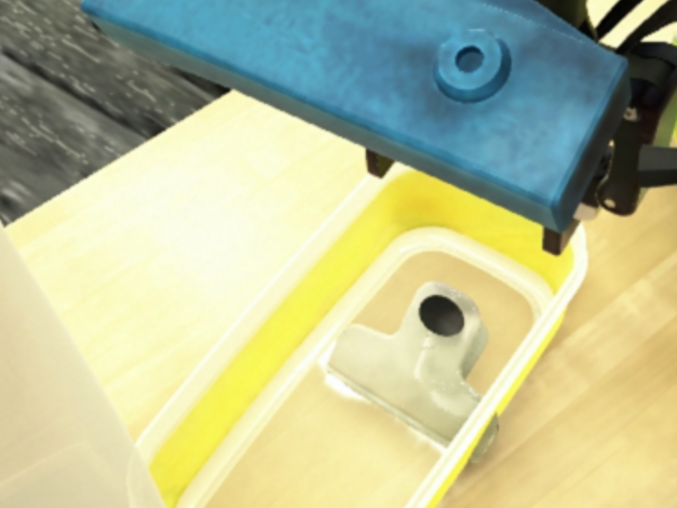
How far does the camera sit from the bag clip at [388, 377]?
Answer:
Its depth is about 528 mm.
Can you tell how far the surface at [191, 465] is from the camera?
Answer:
Approximately 517 mm.
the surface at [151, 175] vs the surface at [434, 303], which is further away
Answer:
The surface at [151, 175].
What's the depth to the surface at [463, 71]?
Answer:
Roughly 237 mm from the viewpoint.
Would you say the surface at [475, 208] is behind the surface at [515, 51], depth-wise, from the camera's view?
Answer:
yep
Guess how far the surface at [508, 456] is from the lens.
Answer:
About 528 mm from the camera.
